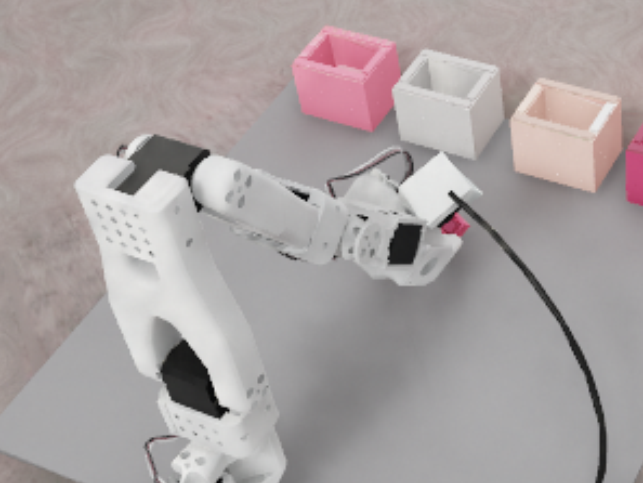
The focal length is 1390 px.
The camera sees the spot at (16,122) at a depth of forty-four inches.
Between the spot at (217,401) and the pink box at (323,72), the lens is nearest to the spot at (217,401).
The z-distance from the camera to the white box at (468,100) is thirty-eight inches.
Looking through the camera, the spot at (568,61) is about forty-one inches away.
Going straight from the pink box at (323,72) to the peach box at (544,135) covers seven inches.
